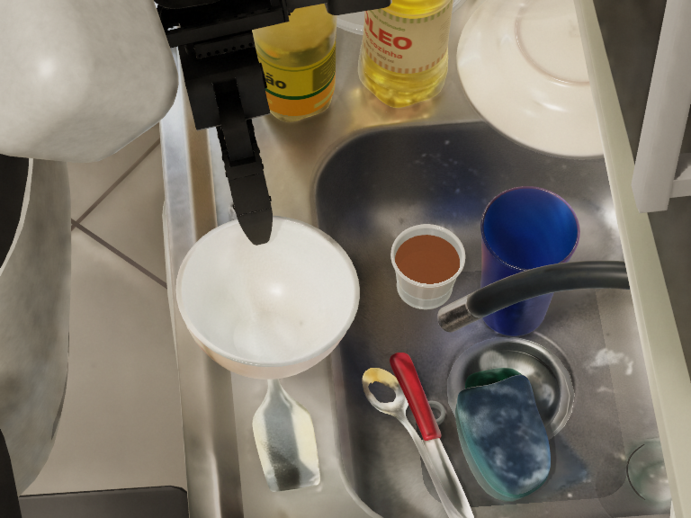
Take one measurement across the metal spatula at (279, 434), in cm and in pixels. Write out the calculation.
Physical span ≈ 4.7 cm
Edges: (254, 439), (313, 429)
Span in pixels = sqrt((313 - 254)^2 + (439 - 429)^2) = 60 px
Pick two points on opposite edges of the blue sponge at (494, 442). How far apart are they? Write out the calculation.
Physical span ≈ 7.2 cm
Edges: (463, 453), (544, 427)
Span in pixels = sqrt((544 - 463)^2 + (453 - 427)^2) = 85 px
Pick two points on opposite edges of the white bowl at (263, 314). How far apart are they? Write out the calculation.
Physical span ≈ 13.5 cm
Edges: (190, 333), (347, 255)
Span in pixels = sqrt((347 - 190)^2 + (333 - 255)^2) = 175 px
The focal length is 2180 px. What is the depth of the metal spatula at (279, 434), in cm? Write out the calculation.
Depth = focal length * physical span / span in pixels = 2180 * 4.7 / 60 = 170.8 cm
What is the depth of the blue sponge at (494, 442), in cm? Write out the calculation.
Depth = focal length * physical span / span in pixels = 2180 * 7.2 / 85 = 184.7 cm
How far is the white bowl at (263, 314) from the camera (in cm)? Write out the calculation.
Depth = focal length * physical span / span in pixels = 2180 * 13.5 / 175 = 168.2 cm
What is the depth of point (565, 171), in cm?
194.5
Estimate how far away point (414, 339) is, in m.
1.911
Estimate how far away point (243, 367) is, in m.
1.574
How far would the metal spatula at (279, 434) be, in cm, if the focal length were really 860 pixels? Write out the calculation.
Depth = focal length * physical span / span in pixels = 860 * 4.7 / 60 = 67.4 cm
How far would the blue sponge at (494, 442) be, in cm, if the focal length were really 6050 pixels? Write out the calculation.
Depth = focal length * physical span / span in pixels = 6050 * 7.2 / 85 = 512.5 cm
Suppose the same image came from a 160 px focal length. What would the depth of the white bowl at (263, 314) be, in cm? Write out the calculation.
Depth = focal length * physical span / span in pixels = 160 * 13.5 / 175 = 12.3 cm
